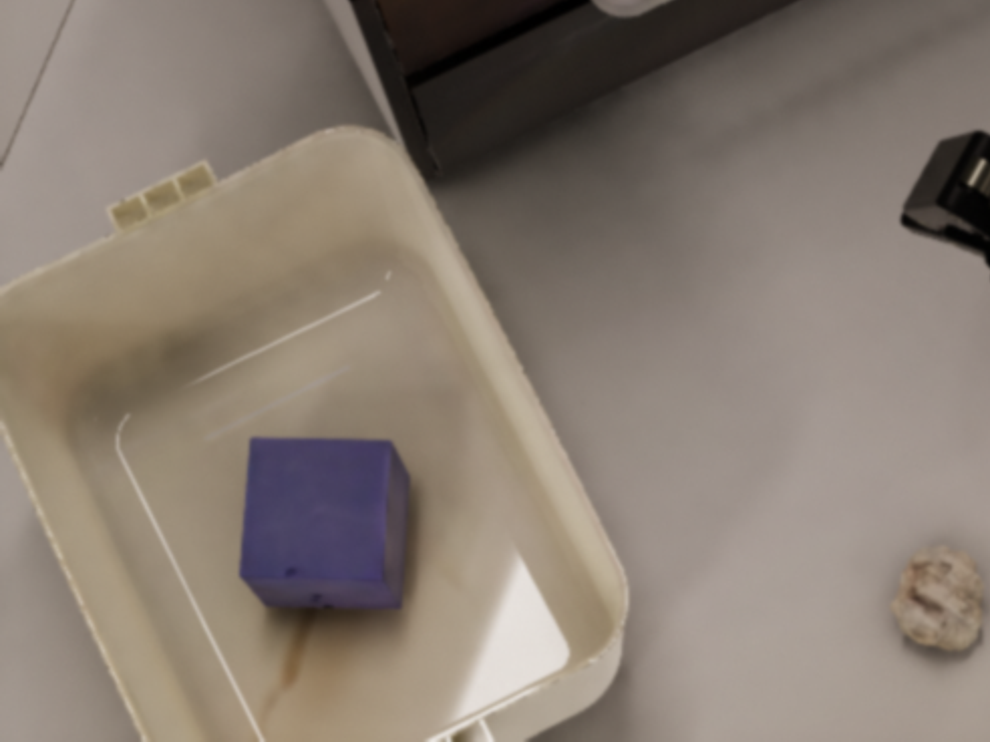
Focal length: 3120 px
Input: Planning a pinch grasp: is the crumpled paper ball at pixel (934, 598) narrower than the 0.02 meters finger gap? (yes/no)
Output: No.
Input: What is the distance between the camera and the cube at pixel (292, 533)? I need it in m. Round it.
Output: About 1.3 meters from the camera.
